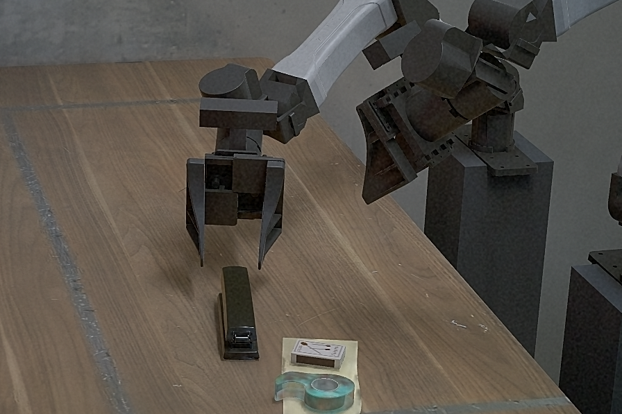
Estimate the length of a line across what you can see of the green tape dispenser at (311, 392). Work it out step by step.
Physical size ≈ 8.1 cm
Edges: (274, 390), (353, 395)
Size in the image = √((353 - 274)² + (395 - 390)²) = 79 px
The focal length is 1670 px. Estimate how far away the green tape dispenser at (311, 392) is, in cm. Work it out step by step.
Distance from the camera = focal length · physical size / size in the image = 1670 · 8.1 / 79 = 171.2 cm
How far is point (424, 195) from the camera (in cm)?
306.0
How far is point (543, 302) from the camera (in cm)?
319.9
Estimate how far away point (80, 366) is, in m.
1.780
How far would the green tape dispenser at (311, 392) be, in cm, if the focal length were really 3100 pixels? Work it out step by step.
Distance from the camera = focal length · physical size / size in the image = 3100 · 8.1 / 79 = 317.8 cm
